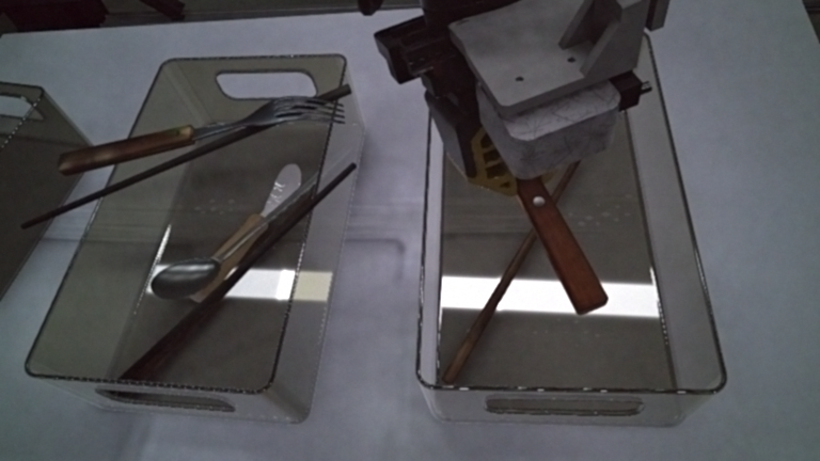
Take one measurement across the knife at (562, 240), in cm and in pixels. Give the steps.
True size ≈ 1.7 cm
Edges: (543, 250), (573, 235)
Apparent size = √((573 - 543)² + (250 - 235)²) = 34 px
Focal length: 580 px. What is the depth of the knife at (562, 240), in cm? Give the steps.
Depth = focal length · true size / apparent size = 580 · 1.7 / 34 = 29.0 cm
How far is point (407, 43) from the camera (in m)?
0.271
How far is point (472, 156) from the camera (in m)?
0.282
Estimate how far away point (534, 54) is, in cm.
21.1
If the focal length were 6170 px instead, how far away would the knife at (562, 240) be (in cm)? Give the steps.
Depth = focal length · true size / apparent size = 6170 · 1.7 / 34 = 308.5 cm
